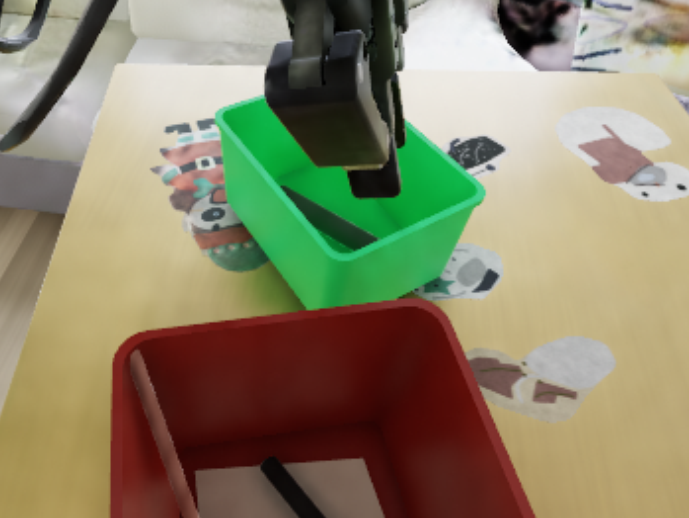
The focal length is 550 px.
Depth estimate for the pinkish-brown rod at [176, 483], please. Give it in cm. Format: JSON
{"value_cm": 21.0}

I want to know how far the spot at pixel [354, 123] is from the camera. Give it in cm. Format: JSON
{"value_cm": 16.9}

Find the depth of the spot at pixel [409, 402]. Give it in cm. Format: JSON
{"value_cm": 26.4}

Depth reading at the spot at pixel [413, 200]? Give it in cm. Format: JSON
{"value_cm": 37.2}

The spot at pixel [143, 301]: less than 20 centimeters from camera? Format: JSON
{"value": false}

